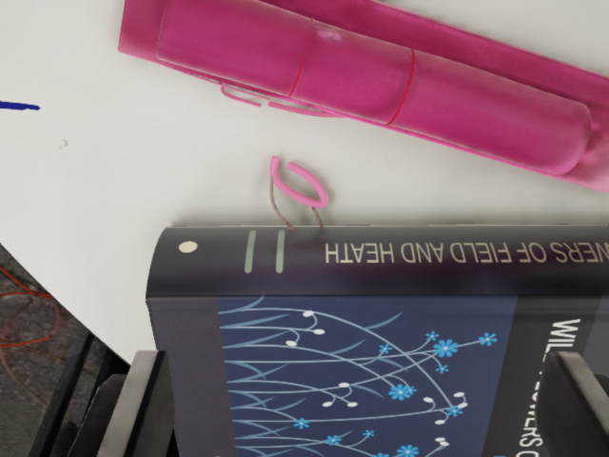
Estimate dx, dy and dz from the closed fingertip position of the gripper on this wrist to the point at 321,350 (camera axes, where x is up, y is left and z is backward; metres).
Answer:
(-0.019, 0.005, -0.095)

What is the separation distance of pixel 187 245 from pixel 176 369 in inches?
2.03

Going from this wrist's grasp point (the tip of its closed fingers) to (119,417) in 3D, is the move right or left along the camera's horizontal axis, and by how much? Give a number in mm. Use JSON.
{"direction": "left", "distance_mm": 48}

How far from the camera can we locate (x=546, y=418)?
14.7 cm

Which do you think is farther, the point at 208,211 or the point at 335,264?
the point at 208,211

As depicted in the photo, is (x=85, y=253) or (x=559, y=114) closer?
(x=559, y=114)

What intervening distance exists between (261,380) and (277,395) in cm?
1.1

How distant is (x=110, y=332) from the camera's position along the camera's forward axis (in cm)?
32.1

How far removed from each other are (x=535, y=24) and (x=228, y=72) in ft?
0.361

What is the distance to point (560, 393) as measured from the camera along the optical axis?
139 millimetres

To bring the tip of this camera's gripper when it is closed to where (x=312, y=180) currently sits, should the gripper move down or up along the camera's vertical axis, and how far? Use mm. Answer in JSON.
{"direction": "up", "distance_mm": 49}

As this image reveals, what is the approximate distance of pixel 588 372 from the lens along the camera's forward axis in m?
0.138

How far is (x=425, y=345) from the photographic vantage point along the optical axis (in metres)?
0.256

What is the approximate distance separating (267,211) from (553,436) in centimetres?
16.2

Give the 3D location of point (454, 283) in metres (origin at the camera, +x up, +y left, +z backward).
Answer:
(-0.021, -0.056, -0.245)

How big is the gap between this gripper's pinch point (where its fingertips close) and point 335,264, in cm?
8.9

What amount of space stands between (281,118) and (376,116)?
4.6 cm

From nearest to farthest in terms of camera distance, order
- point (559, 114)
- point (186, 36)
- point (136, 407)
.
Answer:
point (136, 407) → point (186, 36) → point (559, 114)

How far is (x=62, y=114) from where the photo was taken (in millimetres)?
253

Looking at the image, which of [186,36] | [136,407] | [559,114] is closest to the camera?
[136,407]

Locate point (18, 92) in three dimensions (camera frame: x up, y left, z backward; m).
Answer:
(0.052, 0.109, -0.248)

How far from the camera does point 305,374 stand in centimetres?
26.7

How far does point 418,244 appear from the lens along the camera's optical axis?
26.0 cm

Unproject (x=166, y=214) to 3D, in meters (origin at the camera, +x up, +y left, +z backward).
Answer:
(0.006, 0.059, -0.280)

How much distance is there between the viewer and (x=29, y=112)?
25.3 cm

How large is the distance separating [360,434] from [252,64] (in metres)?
0.170

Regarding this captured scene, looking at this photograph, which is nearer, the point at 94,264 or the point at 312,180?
the point at 312,180
